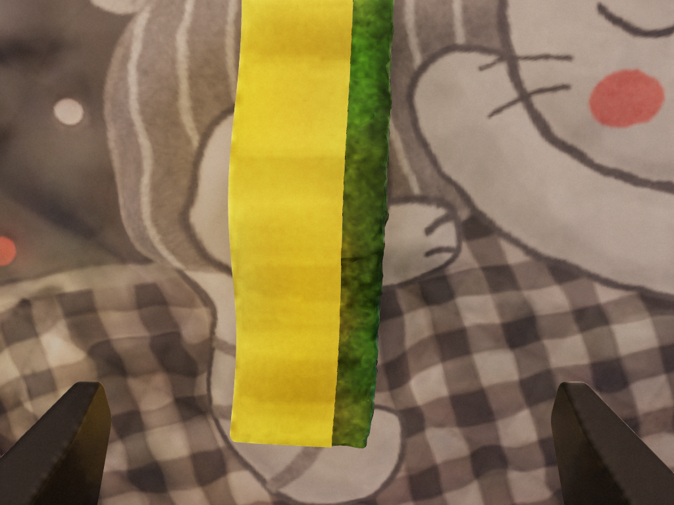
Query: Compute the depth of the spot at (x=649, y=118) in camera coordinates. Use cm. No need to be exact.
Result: 20 cm
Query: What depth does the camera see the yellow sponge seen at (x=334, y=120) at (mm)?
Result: 138 mm
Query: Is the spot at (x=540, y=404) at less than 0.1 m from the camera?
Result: no
